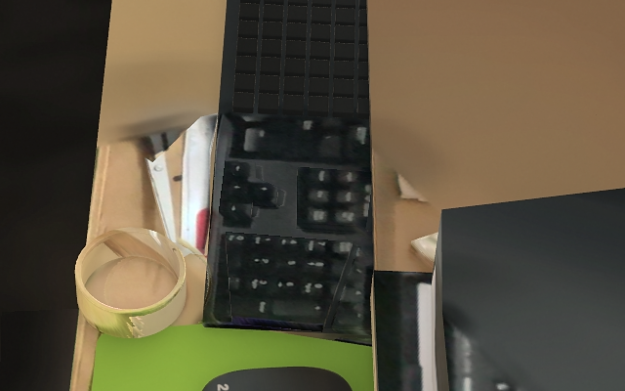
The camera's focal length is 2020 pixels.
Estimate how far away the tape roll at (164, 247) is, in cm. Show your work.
Actual size ≈ 7.6 cm
Edges: (76, 282), (185, 282)
Size in the image = 185 - 76 = 109 px
Distance from the camera = focal length · actual size / size in the image = 2020 · 7.6 / 109 = 140.8 cm
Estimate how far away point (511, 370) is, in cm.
124.5
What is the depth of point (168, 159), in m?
1.506
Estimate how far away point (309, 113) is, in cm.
153.5
